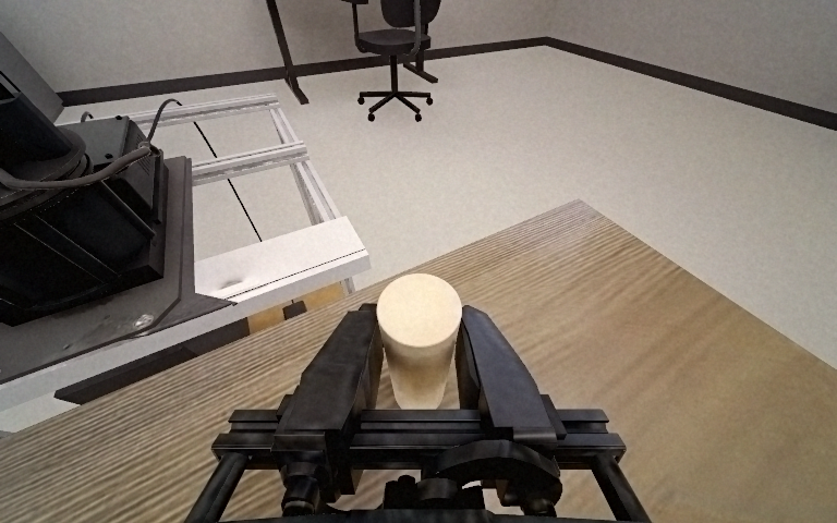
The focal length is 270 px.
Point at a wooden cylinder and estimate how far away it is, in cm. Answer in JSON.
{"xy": [426, 349], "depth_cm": 8.4}
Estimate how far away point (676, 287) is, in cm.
22.0
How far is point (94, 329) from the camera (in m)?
0.182
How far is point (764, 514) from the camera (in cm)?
13.1
